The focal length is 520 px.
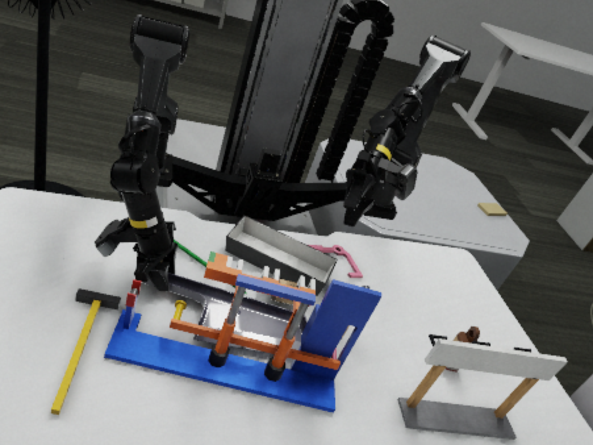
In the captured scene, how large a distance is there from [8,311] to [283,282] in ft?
1.652

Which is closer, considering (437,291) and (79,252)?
(79,252)

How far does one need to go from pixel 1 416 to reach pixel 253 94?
93.9cm

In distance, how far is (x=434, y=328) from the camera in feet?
3.823

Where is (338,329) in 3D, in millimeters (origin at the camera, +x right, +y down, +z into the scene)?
(69, 177, 866)

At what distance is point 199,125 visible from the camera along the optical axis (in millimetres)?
1951

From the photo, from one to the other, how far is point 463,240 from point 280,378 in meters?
1.318

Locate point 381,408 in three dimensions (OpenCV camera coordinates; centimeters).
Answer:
(15.2, 33.3, 94.1)

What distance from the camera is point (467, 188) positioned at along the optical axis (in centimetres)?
241.1

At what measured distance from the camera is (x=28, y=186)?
2.205 metres

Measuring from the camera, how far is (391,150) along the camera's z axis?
1.060 meters

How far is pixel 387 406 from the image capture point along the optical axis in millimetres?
949

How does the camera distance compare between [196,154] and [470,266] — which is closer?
[470,266]

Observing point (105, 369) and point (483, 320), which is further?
point (483, 320)

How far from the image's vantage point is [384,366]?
102.5cm

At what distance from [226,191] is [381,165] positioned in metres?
0.532

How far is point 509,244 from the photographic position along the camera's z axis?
211.7 centimetres
